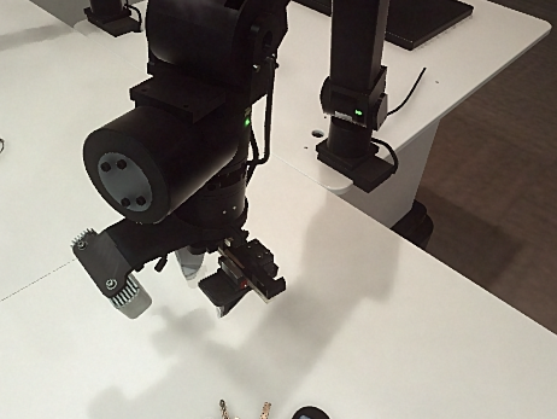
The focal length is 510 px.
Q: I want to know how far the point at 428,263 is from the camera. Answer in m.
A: 0.602 m
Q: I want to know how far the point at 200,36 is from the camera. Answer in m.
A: 0.281 m
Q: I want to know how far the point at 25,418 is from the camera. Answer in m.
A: 0.437 m
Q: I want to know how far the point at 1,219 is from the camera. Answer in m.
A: 0.602 m
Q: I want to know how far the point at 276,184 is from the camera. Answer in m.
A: 0.688 m
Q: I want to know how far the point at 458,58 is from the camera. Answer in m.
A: 0.989 m
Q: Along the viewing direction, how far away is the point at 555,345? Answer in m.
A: 0.531 m
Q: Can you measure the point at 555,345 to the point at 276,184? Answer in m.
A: 0.376 m
